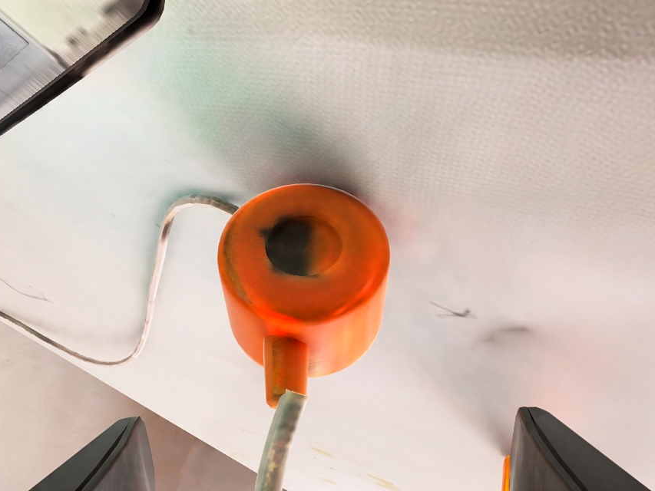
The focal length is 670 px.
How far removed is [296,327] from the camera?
0.461 ft

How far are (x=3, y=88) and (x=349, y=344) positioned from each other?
0.119 metres

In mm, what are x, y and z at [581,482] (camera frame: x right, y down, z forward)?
(27, 26, 72)

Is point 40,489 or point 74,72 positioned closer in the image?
point 40,489

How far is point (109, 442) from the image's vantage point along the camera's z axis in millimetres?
87

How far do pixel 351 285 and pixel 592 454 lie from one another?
71 mm

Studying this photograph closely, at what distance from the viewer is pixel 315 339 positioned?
14.5 cm

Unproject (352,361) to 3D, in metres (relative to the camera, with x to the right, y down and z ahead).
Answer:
(0.006, 0.028, 0.161)

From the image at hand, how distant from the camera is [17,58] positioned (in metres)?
0.169

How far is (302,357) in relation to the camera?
0.470 feet

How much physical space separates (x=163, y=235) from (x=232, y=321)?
70 mm

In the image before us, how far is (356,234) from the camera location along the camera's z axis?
5.96 inches

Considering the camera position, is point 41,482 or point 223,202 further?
point 223,202

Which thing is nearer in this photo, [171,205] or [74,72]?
[74,72]

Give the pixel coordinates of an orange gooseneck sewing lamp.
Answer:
(276, 267)

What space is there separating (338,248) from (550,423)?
0.234 feet

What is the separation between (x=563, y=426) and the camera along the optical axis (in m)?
0.088

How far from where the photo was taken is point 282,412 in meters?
0.135
